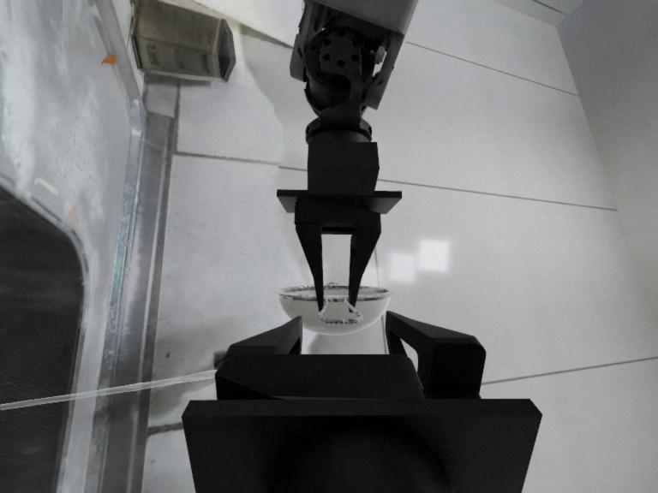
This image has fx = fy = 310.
how far away is point (116, 363) from the camera in this shot
Measure in centimeters.

Around 45.1 cm.

Which one is more distant from the lens: point (77, 346) or point (284, 32)?

Point (284, 32).

I want to know how far point (243, 485) is from point (38, 460). Measure in centimeters.

Around 38.4 cm.

